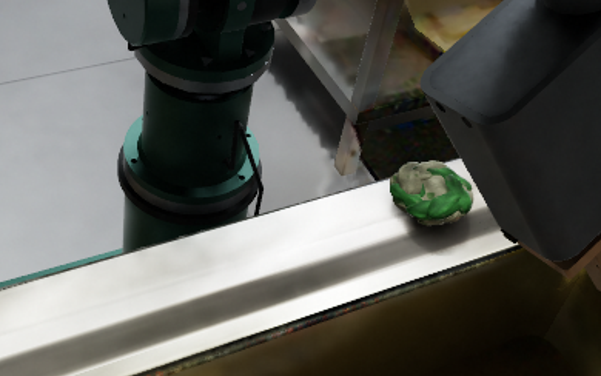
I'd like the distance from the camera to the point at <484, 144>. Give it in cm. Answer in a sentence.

The distance from the camera to the point at <484, 144> is 33.4 cm.

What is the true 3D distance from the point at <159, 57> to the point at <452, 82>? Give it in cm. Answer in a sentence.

Going straight from the point at <159, 57> to the point at <452, 82> covers 47.4 cm.

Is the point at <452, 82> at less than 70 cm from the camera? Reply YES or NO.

YES.

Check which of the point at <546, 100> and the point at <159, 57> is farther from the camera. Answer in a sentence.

Between the point at <546, 100> and the point at <159, 57>, the one lying at greater depth is the point at <159, 57>.

